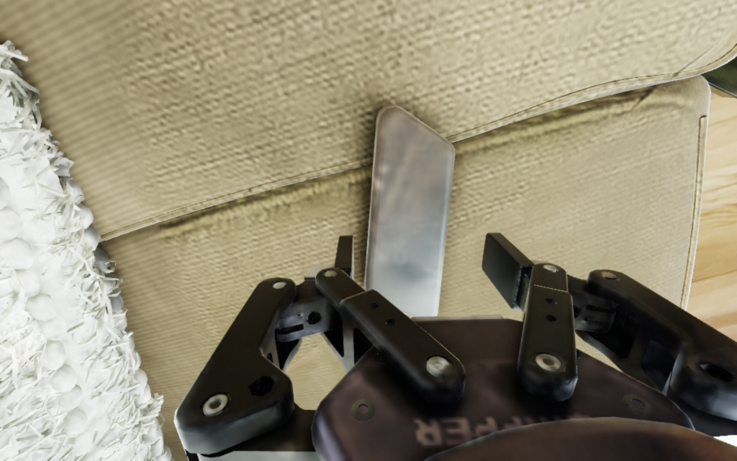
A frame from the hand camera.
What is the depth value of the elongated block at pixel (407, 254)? approx. 19.0 cm
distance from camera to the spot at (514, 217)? approx. 19.7 cm
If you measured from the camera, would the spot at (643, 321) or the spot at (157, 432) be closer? the spot at (643, 321)
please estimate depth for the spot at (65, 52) approx. 15.0 cm
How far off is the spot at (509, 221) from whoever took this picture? approx. 19.7 cm
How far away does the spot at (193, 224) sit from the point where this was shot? approx. 19.5 cm
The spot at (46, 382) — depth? approx. 16.6 cm
